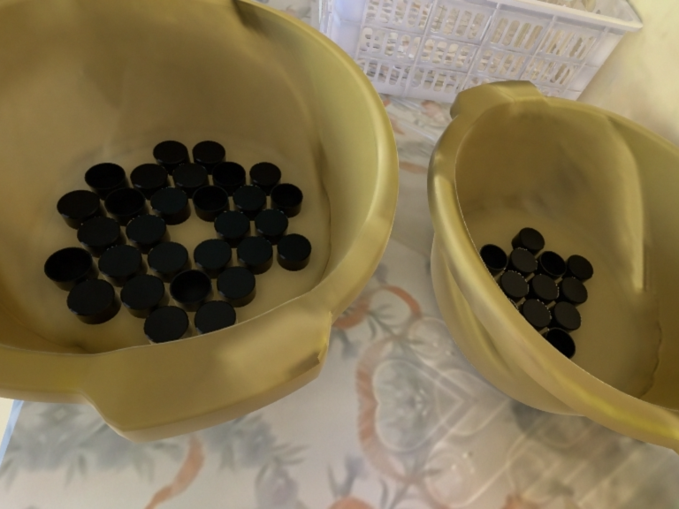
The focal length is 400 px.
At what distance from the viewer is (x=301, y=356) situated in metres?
0.226

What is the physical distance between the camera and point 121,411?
0.204m

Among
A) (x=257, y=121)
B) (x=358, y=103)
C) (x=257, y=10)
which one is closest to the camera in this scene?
(x=358, y=103)

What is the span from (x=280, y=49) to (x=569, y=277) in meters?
0.410

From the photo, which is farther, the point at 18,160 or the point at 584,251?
the point at 584,251

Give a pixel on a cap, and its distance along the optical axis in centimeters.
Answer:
(76,207), 41.2 centimeters

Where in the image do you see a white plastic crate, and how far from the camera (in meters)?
(610, 26), 0.513 meters

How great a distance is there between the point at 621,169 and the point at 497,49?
0.240 metres

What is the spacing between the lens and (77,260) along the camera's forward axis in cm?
40.4

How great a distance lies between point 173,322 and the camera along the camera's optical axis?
367 mm

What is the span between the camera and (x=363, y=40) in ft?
2.170

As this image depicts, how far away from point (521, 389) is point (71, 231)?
44.7 centimetres

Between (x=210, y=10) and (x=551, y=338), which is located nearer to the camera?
(x=210, y=10)

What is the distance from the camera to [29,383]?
0.214 meters

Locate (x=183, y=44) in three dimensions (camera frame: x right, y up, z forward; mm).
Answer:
(-156, 213, 428)

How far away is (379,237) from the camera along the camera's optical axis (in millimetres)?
285

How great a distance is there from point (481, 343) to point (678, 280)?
0.284m

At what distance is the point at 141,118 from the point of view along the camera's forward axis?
468 millimetres

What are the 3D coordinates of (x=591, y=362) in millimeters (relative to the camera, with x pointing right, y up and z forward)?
(281, -121, 425)
